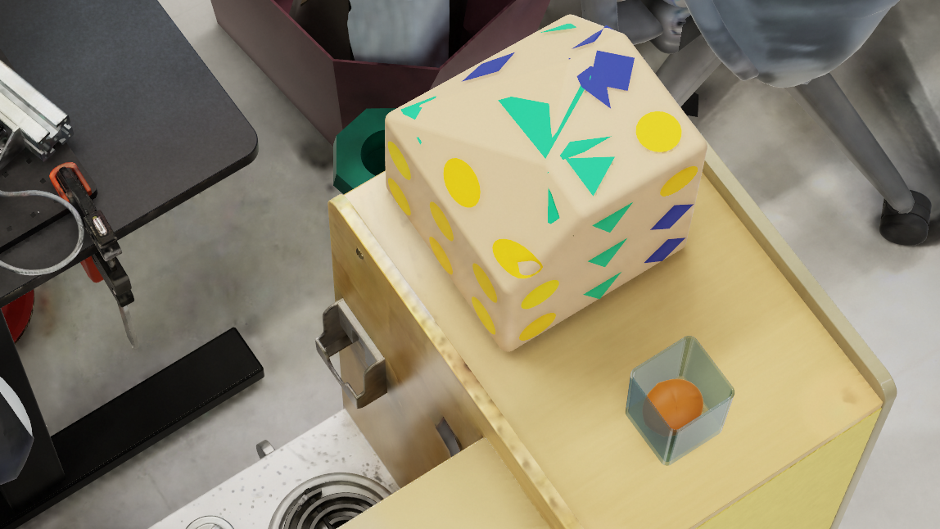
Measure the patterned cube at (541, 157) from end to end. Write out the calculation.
Real size ≈ 20.7 cm
Edge pixels: (483, 60), (619, 286)
Size in the image = √((619 − 483)² + (286 − 60)²) = 264 px
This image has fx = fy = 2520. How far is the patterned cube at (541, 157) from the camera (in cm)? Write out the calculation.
Distance from the camera = focal length × real size ÷ size in the image = 2520 × 20.7 ÷ 264 = 197.6 cm
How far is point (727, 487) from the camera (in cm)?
193.0
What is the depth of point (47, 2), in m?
2.44
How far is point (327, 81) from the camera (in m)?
3.00
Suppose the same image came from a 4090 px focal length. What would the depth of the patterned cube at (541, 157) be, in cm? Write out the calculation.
Distance from the camera = focal length × real size ÷ size in the image = 4090 × 20.7 ÷ 264 = 320.7 cm
